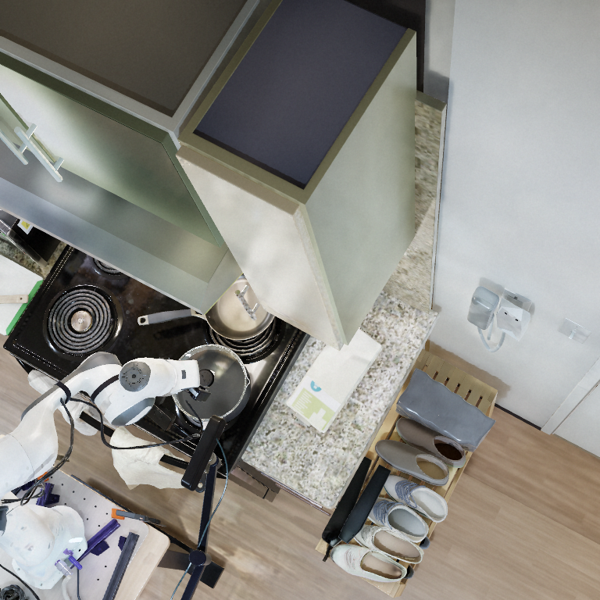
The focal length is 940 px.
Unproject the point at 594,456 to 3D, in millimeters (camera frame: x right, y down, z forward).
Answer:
(1034, 551, 3303)

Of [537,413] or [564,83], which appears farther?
[537,413]

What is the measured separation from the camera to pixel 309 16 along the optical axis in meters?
1.350

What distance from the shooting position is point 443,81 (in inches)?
60.81

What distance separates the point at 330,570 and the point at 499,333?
1.185 metres

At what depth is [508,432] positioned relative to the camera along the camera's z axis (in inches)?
132.31

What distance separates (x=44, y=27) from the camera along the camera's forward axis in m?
1.392

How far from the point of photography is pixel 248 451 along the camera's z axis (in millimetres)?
2582

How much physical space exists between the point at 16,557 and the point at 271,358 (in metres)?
0.832

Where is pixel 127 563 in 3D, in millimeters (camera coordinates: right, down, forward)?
(-475, 727, 2591)

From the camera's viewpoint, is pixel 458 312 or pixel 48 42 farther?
pixel 458 312

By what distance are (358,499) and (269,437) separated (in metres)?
0.478

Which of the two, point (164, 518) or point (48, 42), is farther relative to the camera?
point (164, 518)

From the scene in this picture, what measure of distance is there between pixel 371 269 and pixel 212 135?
63.2 centimetres

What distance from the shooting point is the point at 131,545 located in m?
2.588

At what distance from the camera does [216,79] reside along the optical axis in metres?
1.361

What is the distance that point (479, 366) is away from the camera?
303.9 cm
